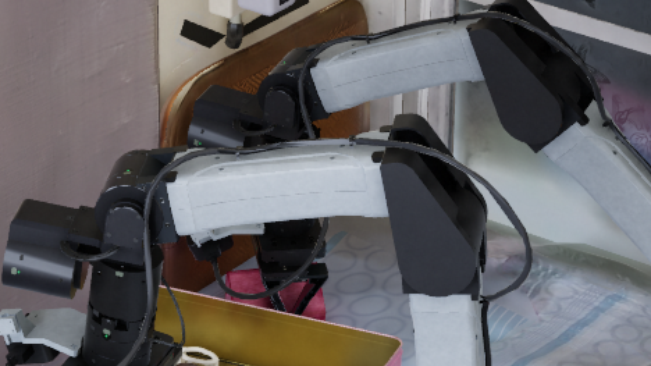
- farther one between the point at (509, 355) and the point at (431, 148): point at (509, 355)
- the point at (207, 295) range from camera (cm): 313
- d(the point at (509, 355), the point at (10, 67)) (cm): 59
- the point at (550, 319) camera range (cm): 324
